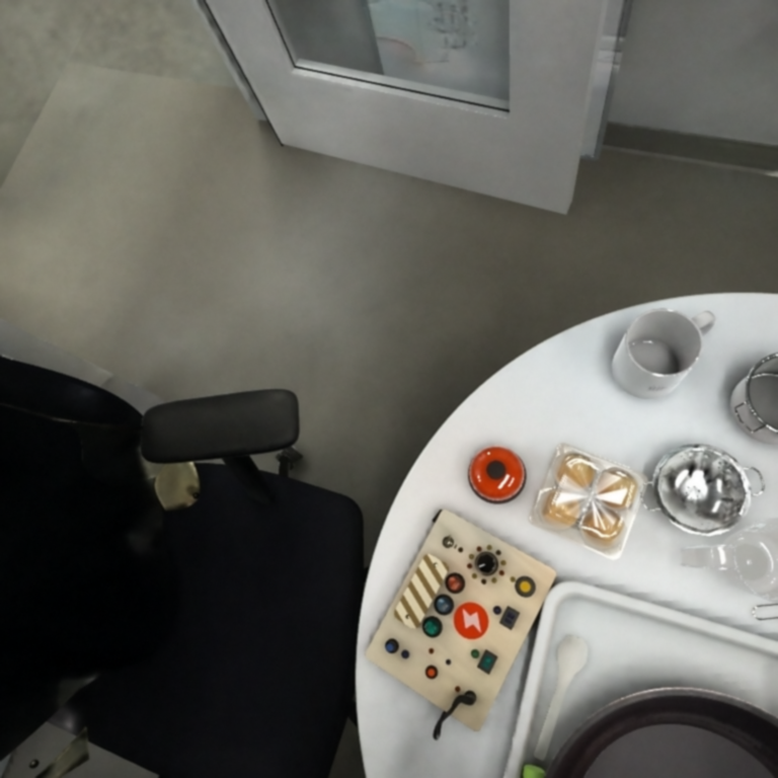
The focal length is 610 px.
will need to grip the mug, how wide is it
Give it in cm. A rough figure will do.
Answer:
8 cm.
What is the longest dimension of the mug? Give it in cm. A rough figure will do.
Answer:
12 cm.
How far does the spoon lie from the point of view of this shot? Give it in cm. A rough figure will do.
Answer:
69 cm.
